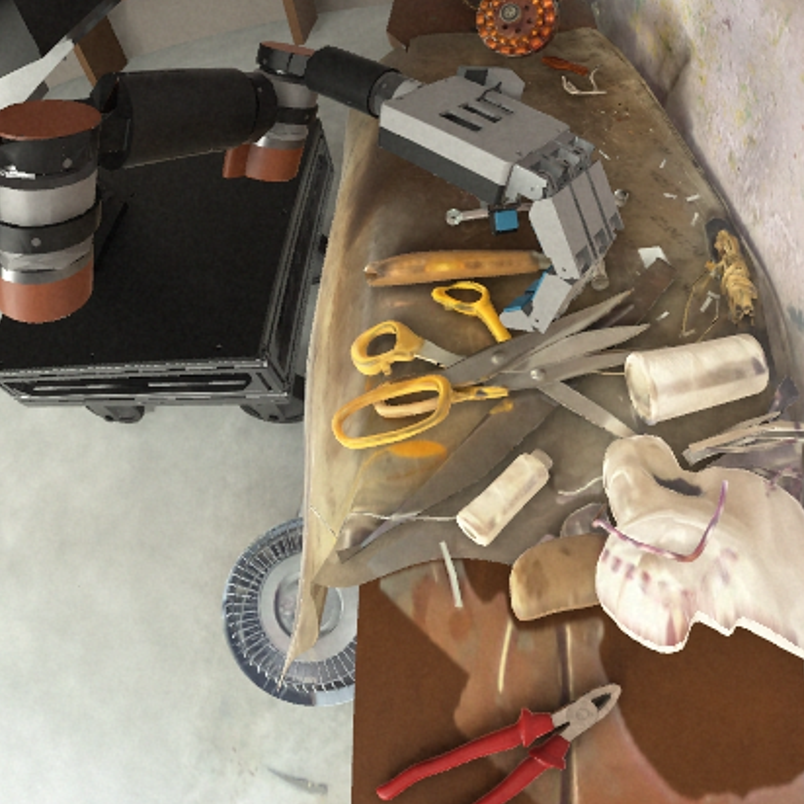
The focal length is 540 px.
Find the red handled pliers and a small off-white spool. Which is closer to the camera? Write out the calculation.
Red handled pliers: pixel (529, 771), depth ≈ 30.0 cm
Small off-white spool: pixel (510, 488), depth ≈ 38.7 cm
Comparison: 30.0 < 38.7
Closer: red handled pliers
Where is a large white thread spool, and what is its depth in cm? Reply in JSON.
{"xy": [678, 393], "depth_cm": 38.5}
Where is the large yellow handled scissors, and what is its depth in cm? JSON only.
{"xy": [465, 369], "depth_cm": 44.5}
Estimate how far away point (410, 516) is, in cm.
40.6
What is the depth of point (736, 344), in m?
0.392
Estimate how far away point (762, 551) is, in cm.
30.9
